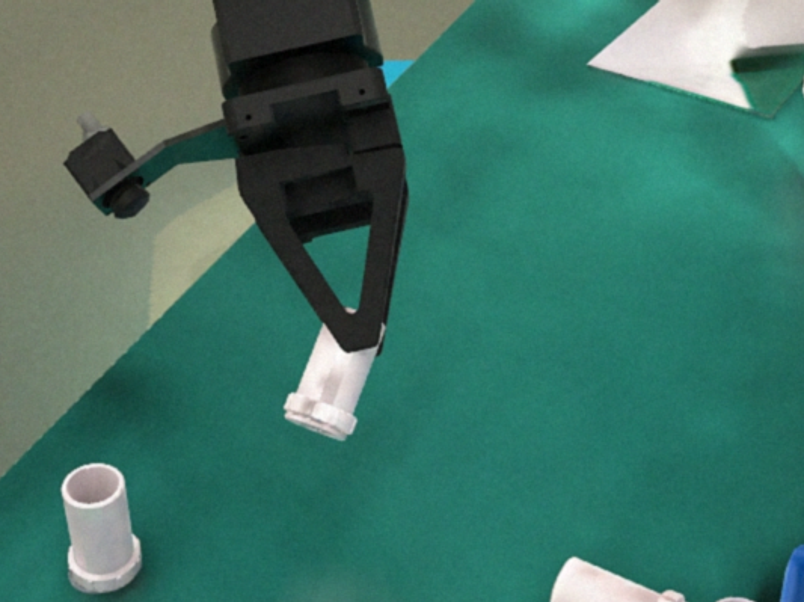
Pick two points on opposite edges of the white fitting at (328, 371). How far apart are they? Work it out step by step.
Real span ≈ 2.4 cm
Opposite edges: (308, 364), (364, 383)
Apparent span = √((364 - 308)² + (383 - 364)²) = 59 px
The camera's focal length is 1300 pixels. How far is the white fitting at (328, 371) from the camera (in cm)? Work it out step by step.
Depth = focal length · real span / apparent span = 1300 · 2.4 / 59 = 52.9 cm
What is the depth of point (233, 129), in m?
0.502
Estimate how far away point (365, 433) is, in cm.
61.8
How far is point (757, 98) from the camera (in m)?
0.883
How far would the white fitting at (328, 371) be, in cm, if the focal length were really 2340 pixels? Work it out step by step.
Depth = focal length · real span / apparent span = 2340 · 2.4 / 59 = 95.2 cm
